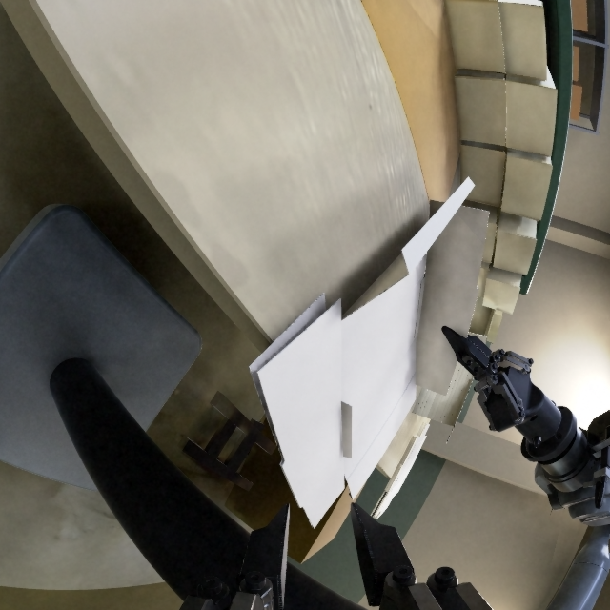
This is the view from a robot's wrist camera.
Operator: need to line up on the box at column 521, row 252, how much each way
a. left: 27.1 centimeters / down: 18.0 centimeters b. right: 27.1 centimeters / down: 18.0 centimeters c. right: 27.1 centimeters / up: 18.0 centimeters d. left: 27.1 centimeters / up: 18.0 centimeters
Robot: c.
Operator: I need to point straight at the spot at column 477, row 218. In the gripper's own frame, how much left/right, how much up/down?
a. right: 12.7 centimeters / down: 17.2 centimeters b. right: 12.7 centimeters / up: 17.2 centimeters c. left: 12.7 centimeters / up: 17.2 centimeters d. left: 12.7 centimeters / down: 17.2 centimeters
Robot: b.
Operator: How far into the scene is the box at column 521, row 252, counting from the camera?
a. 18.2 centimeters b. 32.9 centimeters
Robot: b.
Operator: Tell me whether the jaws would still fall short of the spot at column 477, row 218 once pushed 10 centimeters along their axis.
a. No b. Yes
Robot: a.
